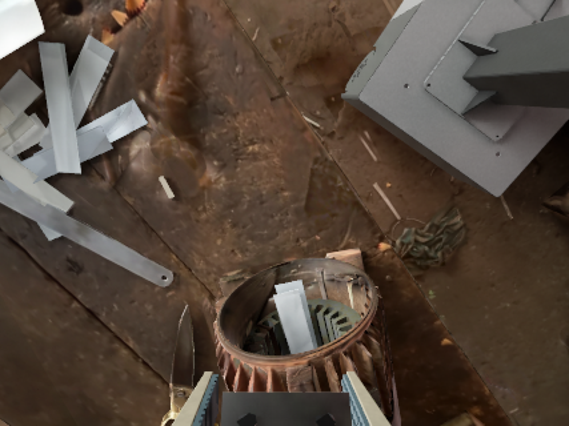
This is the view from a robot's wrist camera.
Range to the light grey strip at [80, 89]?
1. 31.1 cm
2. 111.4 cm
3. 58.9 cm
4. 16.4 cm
1
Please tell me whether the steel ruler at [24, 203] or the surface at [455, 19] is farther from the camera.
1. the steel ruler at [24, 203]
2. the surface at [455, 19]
2
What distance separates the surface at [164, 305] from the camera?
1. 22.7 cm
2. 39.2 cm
2
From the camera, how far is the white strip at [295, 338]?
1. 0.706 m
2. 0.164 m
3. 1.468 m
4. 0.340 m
4
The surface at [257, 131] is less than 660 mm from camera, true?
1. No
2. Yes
2
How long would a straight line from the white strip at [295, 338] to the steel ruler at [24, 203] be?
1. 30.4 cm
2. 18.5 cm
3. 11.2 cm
1
